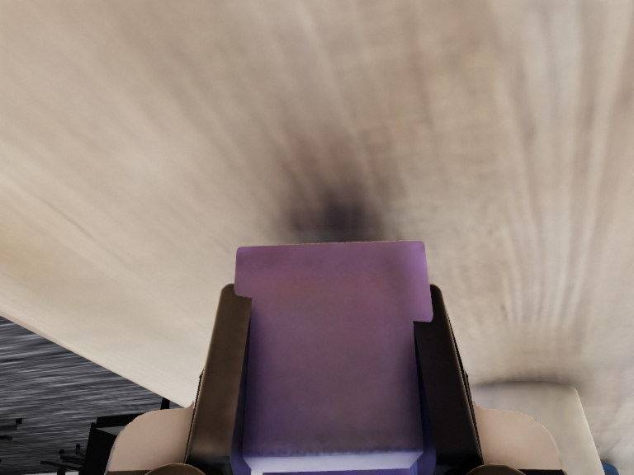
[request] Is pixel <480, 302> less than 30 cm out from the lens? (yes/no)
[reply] Yes.
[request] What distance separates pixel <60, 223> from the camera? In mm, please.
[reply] It's about 135 mm away.
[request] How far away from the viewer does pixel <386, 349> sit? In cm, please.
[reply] 9.9 cm or so.
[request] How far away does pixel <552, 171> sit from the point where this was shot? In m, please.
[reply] I'd estimate 0.117 m.
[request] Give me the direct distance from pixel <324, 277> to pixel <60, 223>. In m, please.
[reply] About 0.070 m.
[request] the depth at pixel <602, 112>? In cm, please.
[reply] Depth: 10.2 cm.
